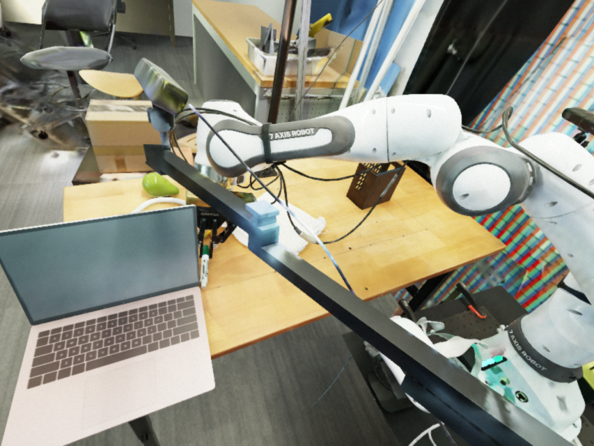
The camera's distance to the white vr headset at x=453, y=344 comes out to 637mm.
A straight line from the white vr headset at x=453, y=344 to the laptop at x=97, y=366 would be 668mm long.
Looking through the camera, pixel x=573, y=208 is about 477mm away.
